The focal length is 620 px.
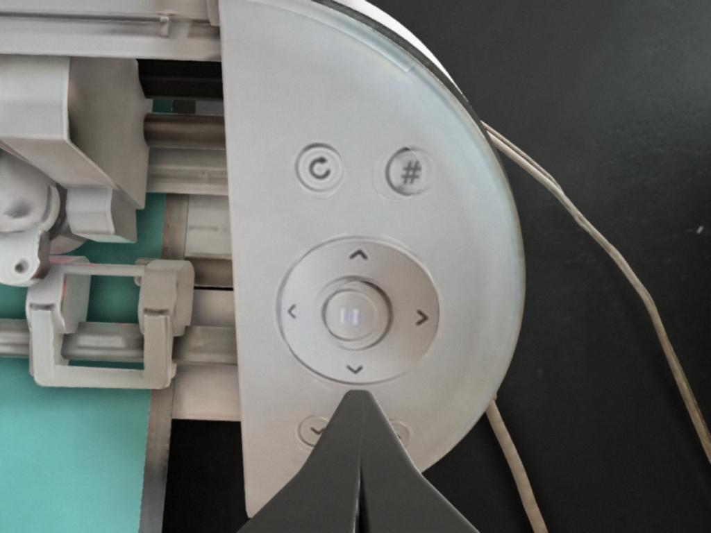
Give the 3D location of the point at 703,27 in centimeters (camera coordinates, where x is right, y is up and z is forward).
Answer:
(13.9, 9.5, 24.6)

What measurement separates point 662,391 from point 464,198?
0.144 metres

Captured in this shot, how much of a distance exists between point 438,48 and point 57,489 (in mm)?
207

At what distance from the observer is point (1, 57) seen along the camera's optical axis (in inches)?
5.46

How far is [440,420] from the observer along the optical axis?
0.160 m

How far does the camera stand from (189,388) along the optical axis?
19.6 centimetres

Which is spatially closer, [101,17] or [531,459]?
[101,17]

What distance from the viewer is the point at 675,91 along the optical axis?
24.3 cm

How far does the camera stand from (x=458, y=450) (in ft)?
0.743

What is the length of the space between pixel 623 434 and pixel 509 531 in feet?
0.180

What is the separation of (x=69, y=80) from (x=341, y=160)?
65mm

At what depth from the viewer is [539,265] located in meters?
0.235

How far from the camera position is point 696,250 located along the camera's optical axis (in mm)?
235

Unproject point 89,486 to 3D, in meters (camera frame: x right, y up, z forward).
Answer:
(-0.082, -0.068, 0.190)

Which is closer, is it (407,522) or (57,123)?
(407,522)

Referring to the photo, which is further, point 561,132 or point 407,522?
point 561,132

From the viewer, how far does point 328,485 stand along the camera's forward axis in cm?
7.4
